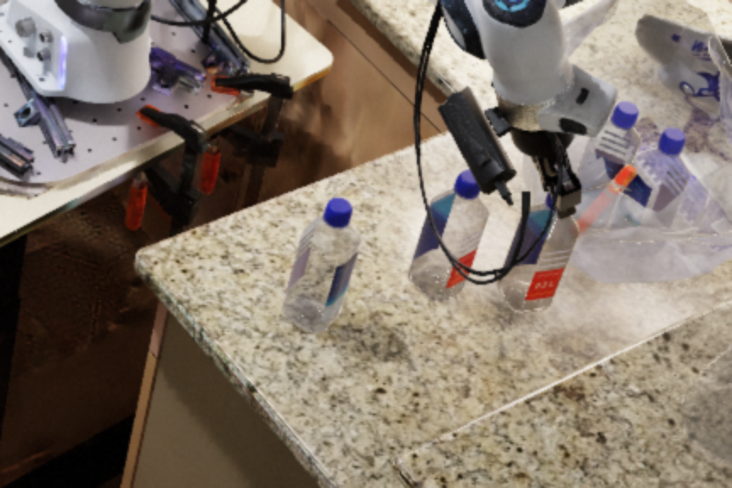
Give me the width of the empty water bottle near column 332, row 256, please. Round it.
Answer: approx. 7cm
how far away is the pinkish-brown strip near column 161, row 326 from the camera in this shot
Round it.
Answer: approx. 264cm
